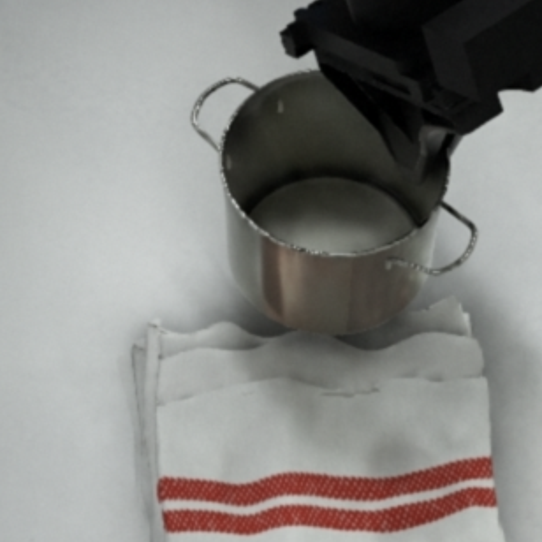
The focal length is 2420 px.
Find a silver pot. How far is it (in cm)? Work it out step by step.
Position in the image: (312, 245)
Edge pixels: (306, 70), (373, 327)
Apparent size = sqrt((373 - 306)^2 + (327 - 70)^2) = 266 px
Real size ≈ 11.1 cm
Distance from the camera = focal length * real size / apparent size = 2420 * 11.1 / 266 = 101.0 cm
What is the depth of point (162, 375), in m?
1.03
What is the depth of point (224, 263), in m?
1.09
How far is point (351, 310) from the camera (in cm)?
101.0
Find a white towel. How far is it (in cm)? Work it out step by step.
Position in the image: (257, 446)
Edge pixels: (144, 517), (490, 462)
Apparent size = sqrt((490 - 144)^2 + (517 - 462)^2) = 350 px
Real size ≈ 14.7 cm
Distance from the camera = focal length * real size / apparent size = 2420 * 14.7 / 350 = 101.6 cm
